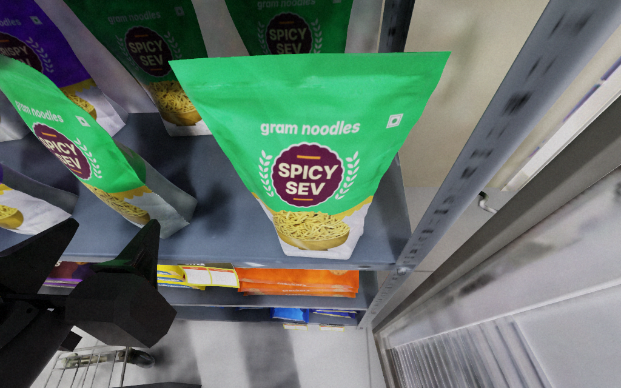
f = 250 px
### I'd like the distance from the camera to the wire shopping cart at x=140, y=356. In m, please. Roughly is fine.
1.02 m

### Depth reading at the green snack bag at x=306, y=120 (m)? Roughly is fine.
0.22 m

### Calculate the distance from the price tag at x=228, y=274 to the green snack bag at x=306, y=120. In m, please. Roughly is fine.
0.33 m

